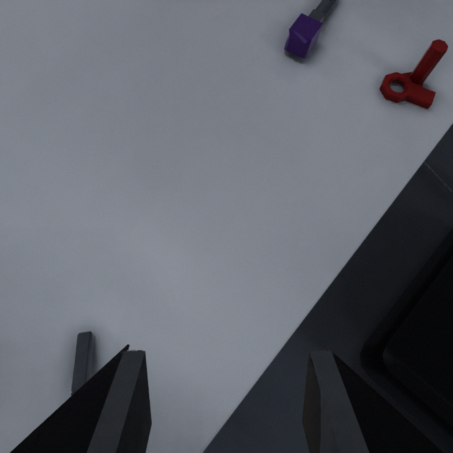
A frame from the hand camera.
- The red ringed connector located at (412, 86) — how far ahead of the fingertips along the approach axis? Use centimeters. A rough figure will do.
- 16cm
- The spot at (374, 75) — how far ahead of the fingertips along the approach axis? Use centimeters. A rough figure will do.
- 17cm
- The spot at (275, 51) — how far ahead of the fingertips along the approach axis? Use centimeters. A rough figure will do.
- 18cm
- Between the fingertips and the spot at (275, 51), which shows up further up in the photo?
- The spot at (275, 51)
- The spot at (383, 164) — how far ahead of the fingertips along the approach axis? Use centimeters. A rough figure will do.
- 13cm
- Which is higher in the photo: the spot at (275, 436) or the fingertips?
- The fingertips
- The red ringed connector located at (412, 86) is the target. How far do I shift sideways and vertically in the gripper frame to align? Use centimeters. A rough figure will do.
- 11cm right, then 8cm up
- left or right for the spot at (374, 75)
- Right
